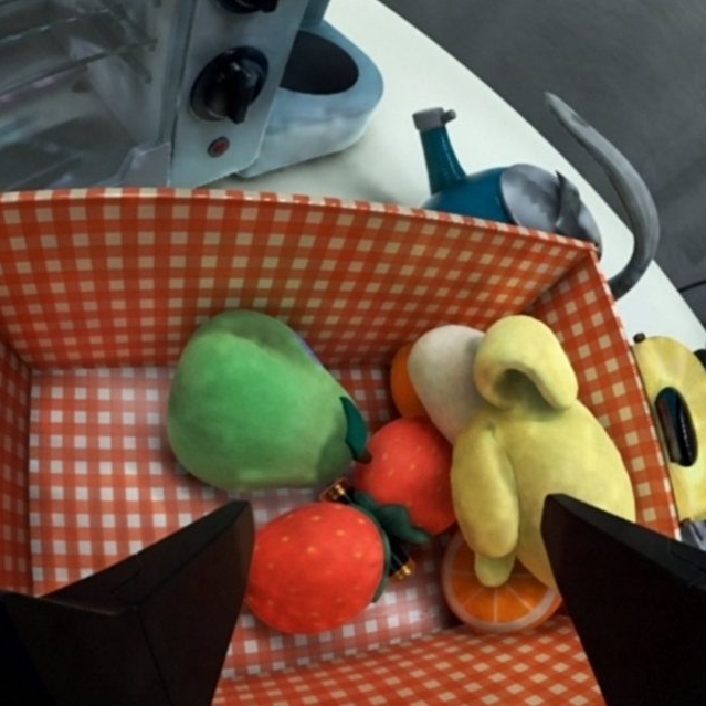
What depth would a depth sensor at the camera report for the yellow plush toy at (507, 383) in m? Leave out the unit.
0.161
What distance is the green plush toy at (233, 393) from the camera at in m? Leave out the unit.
0.158
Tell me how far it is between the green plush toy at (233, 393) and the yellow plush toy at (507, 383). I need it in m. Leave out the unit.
0.091
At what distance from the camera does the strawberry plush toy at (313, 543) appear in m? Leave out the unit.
0.154
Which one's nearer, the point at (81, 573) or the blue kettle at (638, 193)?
point at (81, 573)
